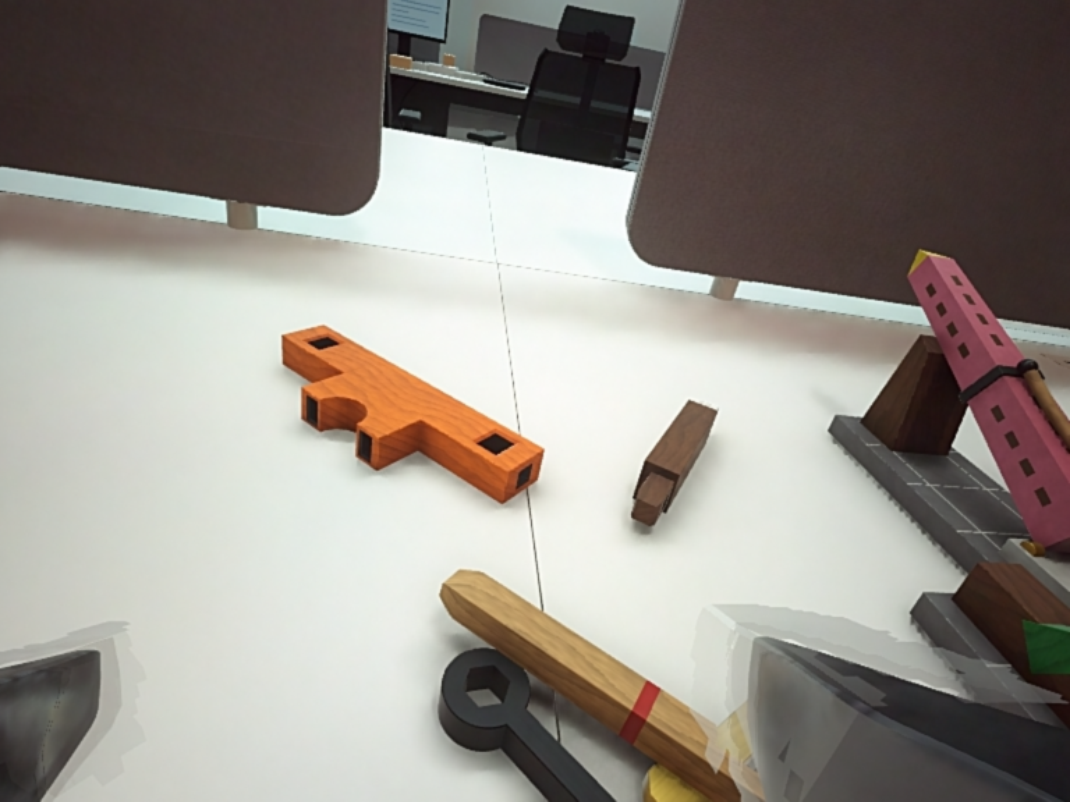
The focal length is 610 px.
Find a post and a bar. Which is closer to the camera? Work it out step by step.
Post: at (695, 430), depth ≈ 27.1 cm
Bar: at (479, 599), depth ≈ 16.5 cm
Compare the depths: 16.5 < 27.1
Answer: bar
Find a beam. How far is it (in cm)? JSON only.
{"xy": [473, 447], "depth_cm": 23.6}
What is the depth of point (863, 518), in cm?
27.1
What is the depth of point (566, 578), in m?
0.21
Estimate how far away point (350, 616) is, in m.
0.18
